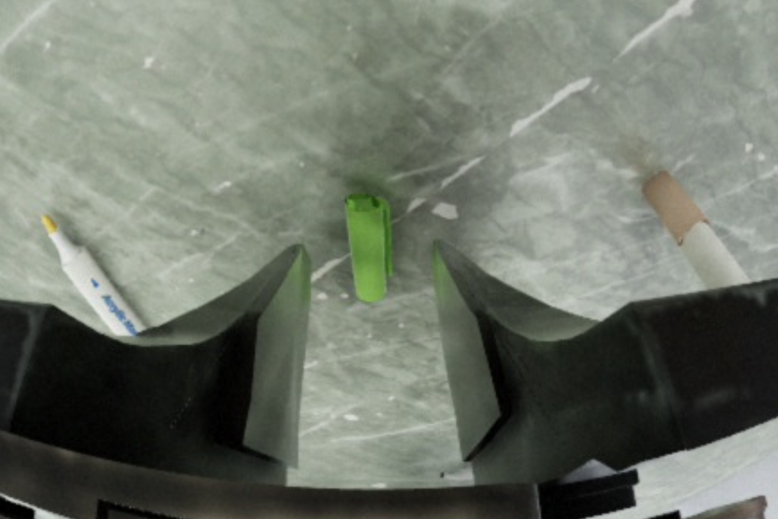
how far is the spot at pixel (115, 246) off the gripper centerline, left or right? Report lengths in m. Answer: For the spot at pixel (115, 246): 0.101m left.
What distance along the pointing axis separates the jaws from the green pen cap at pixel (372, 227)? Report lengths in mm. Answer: About 7mm, forward only.
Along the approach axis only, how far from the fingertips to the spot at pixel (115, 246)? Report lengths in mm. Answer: About 14mm, forward only.
